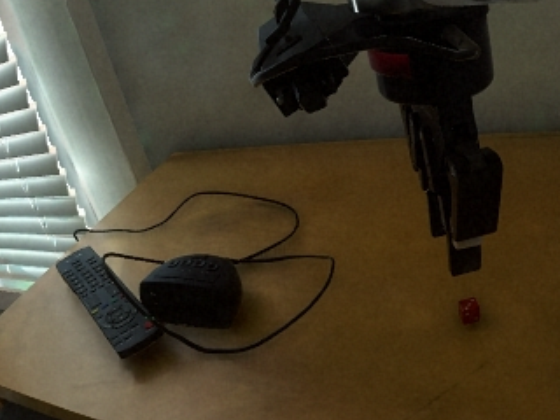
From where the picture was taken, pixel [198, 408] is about 40.9 centimetres away.
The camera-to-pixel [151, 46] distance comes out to 80.4 centimetres.
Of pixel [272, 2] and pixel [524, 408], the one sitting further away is pixel [272, 2].
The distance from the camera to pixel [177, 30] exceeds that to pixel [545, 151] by 16.4 centimetres.
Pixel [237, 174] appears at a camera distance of 76.5 centimetres.
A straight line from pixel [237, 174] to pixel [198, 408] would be 41.0 centimetres long.
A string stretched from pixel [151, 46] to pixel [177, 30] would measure 5.6 centimetres.
